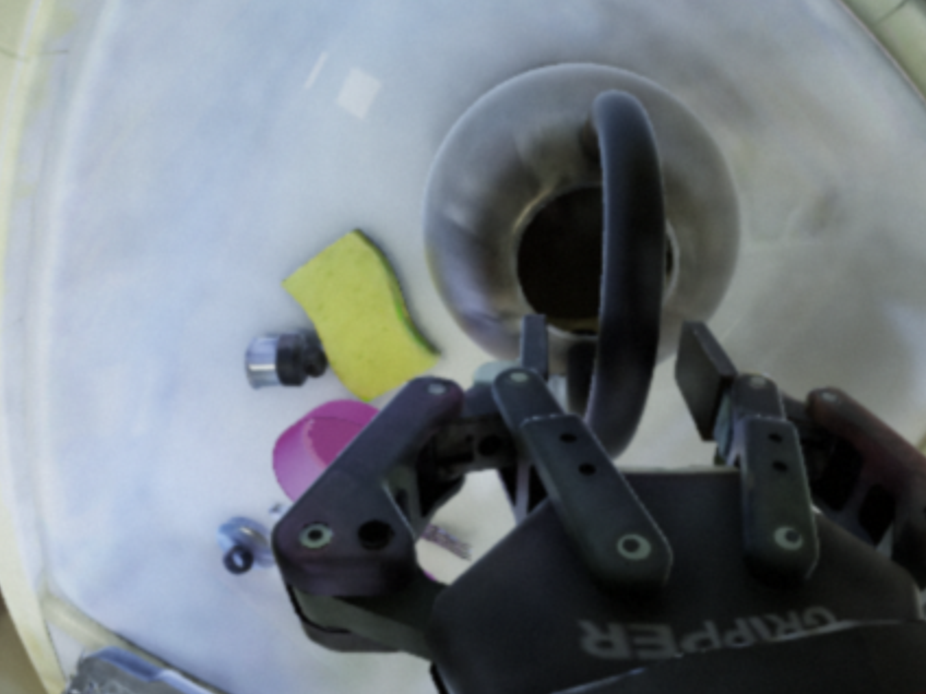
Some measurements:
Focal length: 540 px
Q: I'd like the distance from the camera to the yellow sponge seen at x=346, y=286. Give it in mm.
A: 364mm
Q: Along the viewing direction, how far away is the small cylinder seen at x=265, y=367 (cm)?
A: 38.2cm
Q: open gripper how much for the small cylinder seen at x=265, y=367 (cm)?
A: 4.0cm
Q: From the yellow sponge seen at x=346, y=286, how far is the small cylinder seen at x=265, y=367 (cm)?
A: 9.3cm
